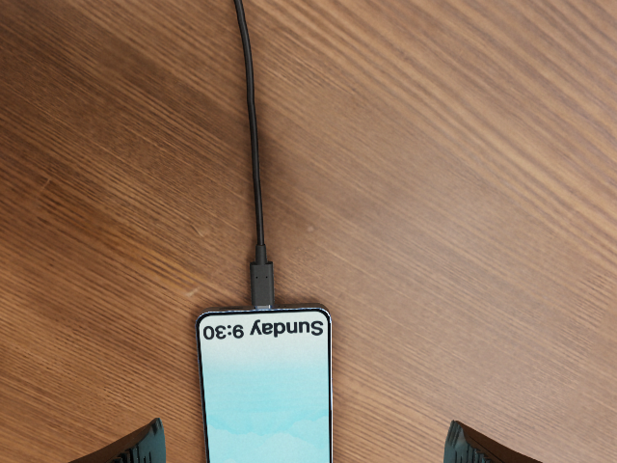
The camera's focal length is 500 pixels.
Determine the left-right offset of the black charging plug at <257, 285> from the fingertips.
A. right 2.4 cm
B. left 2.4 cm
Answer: B.
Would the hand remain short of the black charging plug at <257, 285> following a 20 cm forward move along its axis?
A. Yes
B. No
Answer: B.
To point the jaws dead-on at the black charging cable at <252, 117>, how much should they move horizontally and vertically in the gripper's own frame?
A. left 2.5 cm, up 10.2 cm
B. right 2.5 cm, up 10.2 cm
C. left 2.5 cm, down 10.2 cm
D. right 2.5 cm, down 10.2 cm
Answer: A.
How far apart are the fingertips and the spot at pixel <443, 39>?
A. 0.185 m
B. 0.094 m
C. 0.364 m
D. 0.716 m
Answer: A.
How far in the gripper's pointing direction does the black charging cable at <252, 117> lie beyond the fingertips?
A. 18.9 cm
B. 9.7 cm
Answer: B.
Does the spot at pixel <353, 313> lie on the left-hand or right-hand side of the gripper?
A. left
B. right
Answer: B.
